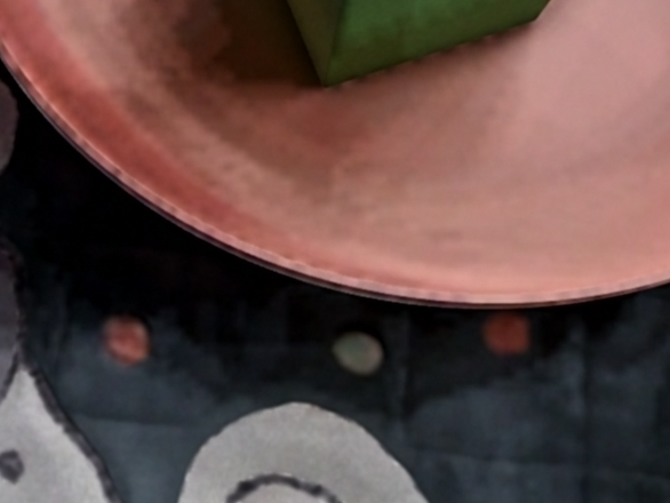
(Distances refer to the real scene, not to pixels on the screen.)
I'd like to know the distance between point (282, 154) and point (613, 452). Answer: 3.5 in
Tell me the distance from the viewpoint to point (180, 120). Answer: 4.8 in
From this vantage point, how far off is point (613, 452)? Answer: 5.1 in
